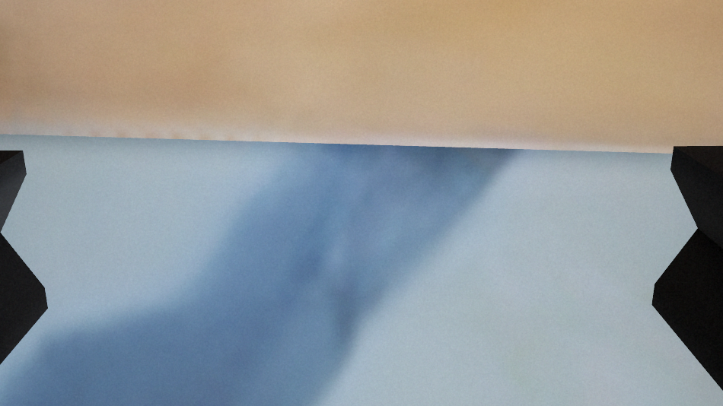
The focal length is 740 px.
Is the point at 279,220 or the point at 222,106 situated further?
the point at 279,220

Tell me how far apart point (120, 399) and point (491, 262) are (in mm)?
123

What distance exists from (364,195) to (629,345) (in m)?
0.094

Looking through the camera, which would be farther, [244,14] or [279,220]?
[279,220]

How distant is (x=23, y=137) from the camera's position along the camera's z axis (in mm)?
221

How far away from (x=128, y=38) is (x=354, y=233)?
0.278 ft

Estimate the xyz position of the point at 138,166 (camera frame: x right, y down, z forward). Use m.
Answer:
(-0.067, -0.011, 0.222)

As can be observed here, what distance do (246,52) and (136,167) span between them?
2.04 inches

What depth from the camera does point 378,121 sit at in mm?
203

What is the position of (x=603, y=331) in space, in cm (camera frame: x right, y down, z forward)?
(7.4, 3.9, 22.9)

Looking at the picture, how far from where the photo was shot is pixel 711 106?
203 millimetres

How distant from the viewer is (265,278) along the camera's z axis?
22.7cm

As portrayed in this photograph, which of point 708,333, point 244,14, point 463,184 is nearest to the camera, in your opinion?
point 708,333

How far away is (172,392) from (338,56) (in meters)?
0.116

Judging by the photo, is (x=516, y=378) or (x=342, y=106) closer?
(x=342, y=106)

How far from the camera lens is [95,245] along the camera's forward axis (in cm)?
22.5

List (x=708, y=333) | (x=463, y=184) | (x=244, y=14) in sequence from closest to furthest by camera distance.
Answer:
(x=708, y=333), (x=244, y=14), (x=463, y=184)

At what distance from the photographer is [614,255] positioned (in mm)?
226

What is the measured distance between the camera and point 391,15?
7.86 inches

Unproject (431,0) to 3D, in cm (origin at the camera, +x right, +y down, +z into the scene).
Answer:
(1.9, -5.4, 19.9)

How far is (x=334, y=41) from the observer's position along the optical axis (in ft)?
0.658

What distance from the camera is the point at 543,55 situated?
0.659 ft

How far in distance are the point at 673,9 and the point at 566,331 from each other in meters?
0.098
